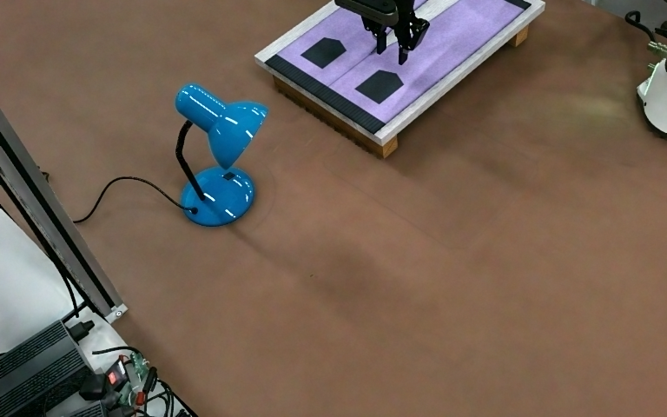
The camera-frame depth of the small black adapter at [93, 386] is 1.15m.
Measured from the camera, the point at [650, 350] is 1.12m away.
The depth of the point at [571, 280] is 1.21m.
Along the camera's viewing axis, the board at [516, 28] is 1.47m out.
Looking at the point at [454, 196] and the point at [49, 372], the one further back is the point at [454, 196].
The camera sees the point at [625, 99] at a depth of 1.43m.
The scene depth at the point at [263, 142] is 1.47m.
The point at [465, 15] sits 1.49m from the camera.
